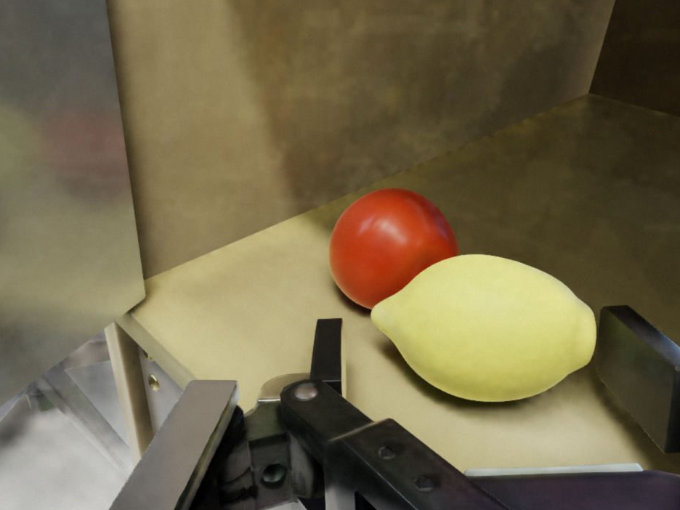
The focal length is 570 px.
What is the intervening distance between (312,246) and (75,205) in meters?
0.096

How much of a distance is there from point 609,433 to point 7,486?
1.055 metres

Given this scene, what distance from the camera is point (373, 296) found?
181mm

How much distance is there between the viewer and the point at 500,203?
26.6 centimetres

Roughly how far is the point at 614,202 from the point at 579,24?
157 mm

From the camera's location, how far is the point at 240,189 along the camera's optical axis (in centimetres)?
21.7

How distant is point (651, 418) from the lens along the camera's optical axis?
5.25 inches

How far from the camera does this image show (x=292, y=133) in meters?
0.224

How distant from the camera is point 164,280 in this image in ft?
0.664

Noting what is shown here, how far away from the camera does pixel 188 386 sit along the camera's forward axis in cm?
11.3

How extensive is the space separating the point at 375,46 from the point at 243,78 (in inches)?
2.73

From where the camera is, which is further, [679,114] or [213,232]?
[679,114]

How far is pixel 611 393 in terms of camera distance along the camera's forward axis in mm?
168

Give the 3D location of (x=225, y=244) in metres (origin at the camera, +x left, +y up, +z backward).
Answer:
(0.045, 0.004, -0.223)

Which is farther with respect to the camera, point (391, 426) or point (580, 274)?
point (580, 274)

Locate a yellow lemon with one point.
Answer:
(499, 342)

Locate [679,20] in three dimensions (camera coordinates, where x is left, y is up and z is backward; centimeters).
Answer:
(-22.2, 15.3, -37.0)

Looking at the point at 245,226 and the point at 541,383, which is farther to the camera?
the point at 245,226
